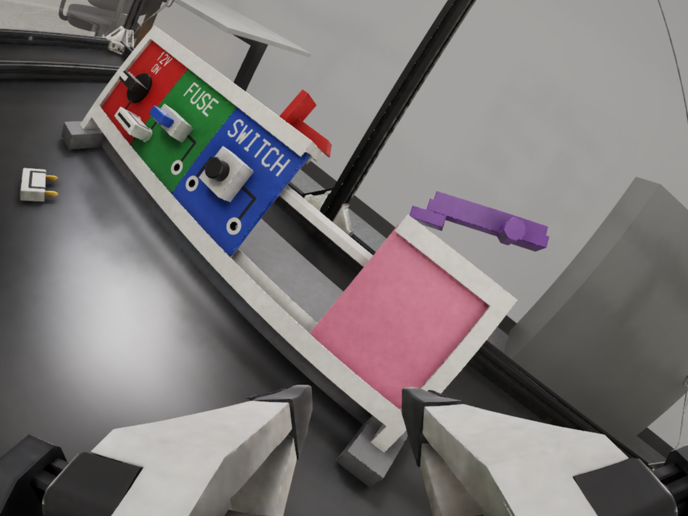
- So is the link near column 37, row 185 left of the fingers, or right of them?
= left
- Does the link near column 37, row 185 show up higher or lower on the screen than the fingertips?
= higher
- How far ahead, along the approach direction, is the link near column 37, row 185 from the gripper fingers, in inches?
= 4.8
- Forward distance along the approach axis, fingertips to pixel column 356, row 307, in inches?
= 4.8
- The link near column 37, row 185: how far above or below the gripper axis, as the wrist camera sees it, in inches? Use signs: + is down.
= -3.3
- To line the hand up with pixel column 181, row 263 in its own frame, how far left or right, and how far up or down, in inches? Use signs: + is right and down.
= [-6.2, -0.5]
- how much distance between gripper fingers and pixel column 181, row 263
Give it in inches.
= 9.2
